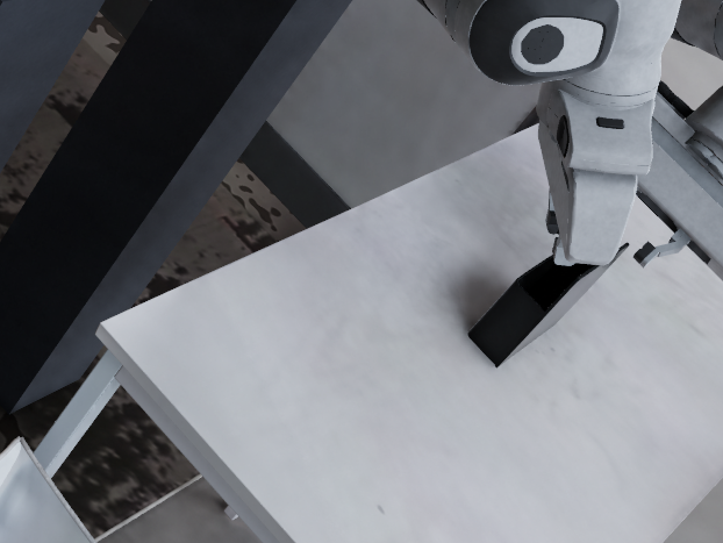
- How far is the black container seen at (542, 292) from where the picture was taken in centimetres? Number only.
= 151
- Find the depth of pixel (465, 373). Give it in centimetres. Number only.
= 139
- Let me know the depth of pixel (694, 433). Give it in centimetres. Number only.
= 153
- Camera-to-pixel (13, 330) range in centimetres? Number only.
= 206
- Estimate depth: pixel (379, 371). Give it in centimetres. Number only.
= 132
